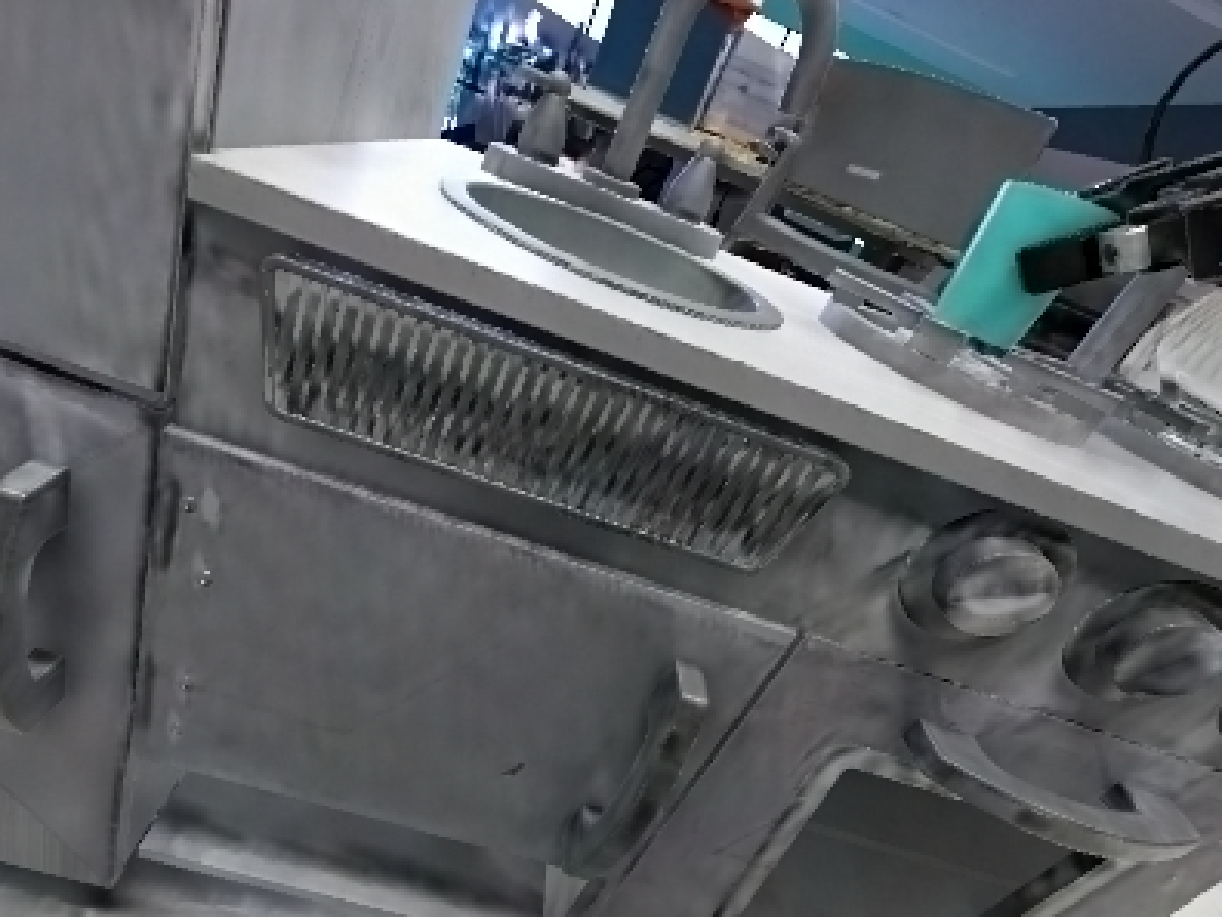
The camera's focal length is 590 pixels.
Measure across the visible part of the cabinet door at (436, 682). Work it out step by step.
Actual span ≈ 22.1 cm
Opposite edges: (145, 587), (700, 768)
Span in pixels = √((700 − 145)² + (768 − 587)²) = 584 px
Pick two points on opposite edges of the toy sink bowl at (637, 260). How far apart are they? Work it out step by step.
Actual span ≈ 15.1 cm
Opposite edges: (438, 185), (783, 323)
Span in pixels = √((783 − 438)² + (323 − 185)²) = 372 px
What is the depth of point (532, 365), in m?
0.181
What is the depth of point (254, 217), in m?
0.166
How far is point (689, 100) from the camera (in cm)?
141.5
